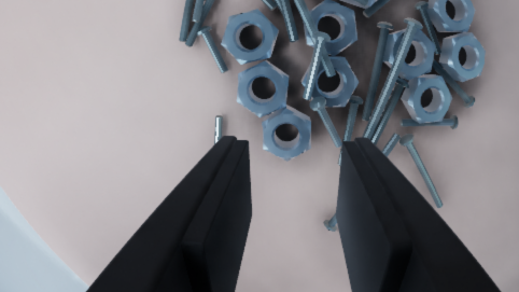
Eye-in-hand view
Distance from the claw tips to the nut at pixel (303, 139) is estimated at three centimetres.
To center the spot at pixel (75, 32) on the tool axis, the gripper moves ten centimetres to the left and five centimetres up.
The left/right gap between the gripper fingers and the spot at pixel (138, 137) measures seven centimetres to the left.
From the fingertips, the distance to the spot at pixel (127, 155) comes to nine centimetres.
Moving straight along its axis, the tool tip reaches the level of the spot at pixel (138, 137) after four centimetres.
The spot at pixel (75, 32) has a depth from the camera of ten centimetres.
